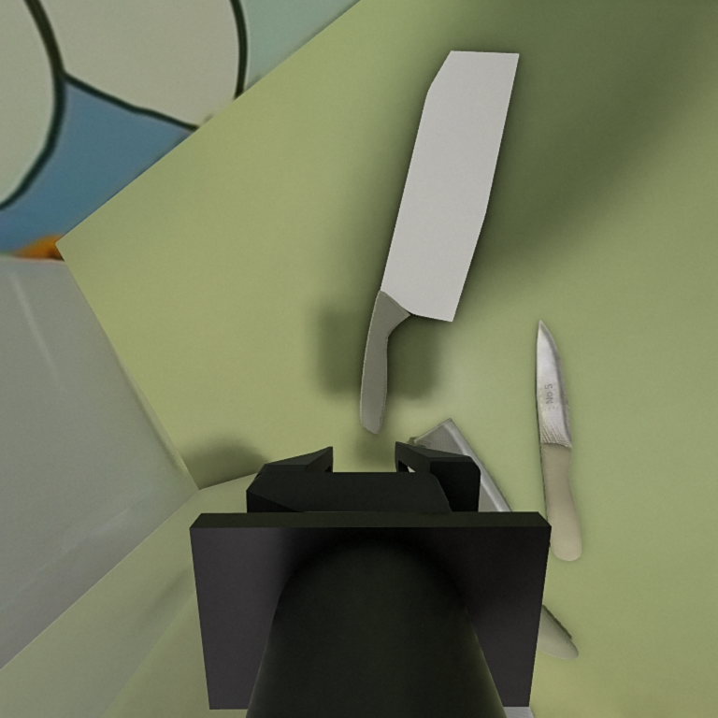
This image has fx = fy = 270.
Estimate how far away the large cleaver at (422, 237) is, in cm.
21.7
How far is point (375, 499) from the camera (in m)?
0.09
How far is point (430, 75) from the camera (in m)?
0.20
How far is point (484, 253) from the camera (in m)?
0.22
